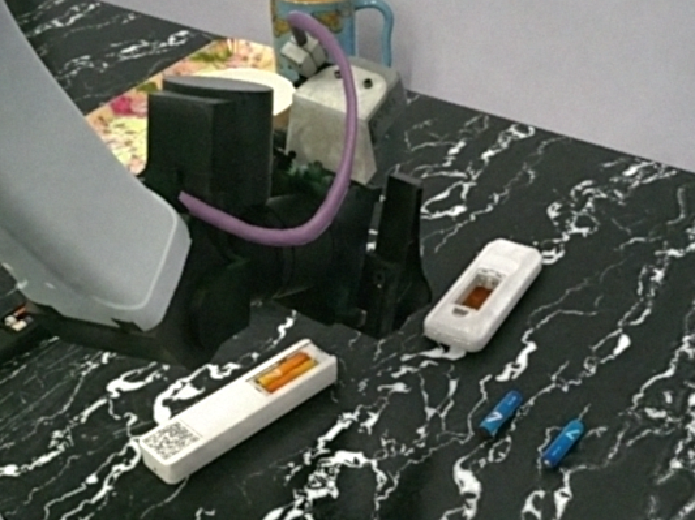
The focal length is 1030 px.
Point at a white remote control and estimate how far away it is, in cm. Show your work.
Location: (179, 452)
Opposite edges: (148, 466), (332, 355)
Apparent size = √((332 - 148)² + (466 - 355)²) = 215 px
Real size ≈ 15.3 cm
Depth = focal length · real size / apparent size = 1030 · 15.3 / 215 = 73.3 cm
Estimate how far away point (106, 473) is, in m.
0.683
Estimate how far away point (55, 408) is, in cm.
73.0
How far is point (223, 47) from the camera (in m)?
1.178
